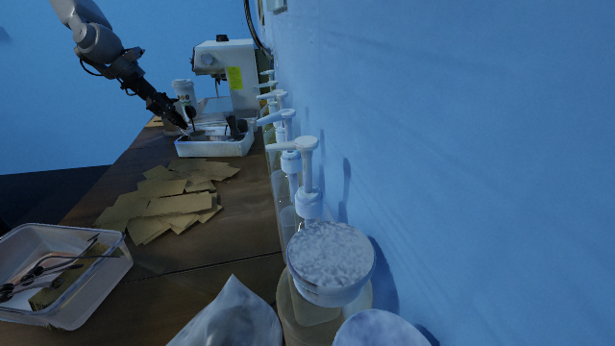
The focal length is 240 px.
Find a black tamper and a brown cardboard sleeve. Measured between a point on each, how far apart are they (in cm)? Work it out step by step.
Black tamper: at (231, 119), depth ≈ 79.1 cm
Brown cardboard sleeve: at (203, 165), depth ≈ 77.7 cm
Difference in the image plane ≈ 17.4 cm
Depth difference = 79.1 − 77.7 = 1.4 cm
Distance = √(difference in the image plane² + depth difference²) = √(17.4² + 1.4²) = 17.5 cm
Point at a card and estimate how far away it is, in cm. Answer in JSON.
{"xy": [138, 231], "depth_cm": 55.1}
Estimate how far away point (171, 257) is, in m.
0.49
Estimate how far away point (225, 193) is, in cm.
66.8
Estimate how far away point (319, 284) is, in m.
0.18
